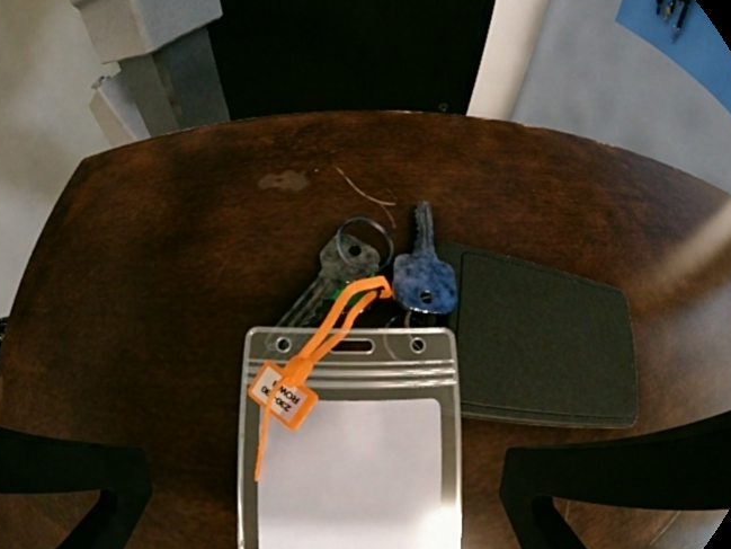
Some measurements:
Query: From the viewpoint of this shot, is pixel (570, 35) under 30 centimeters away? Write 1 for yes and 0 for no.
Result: 0
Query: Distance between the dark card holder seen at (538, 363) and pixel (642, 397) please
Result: 7.0 centimeters
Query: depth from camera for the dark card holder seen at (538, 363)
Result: It's 9.6 centimeters away.
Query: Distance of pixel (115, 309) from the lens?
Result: 10.1 centimeters from the camera.
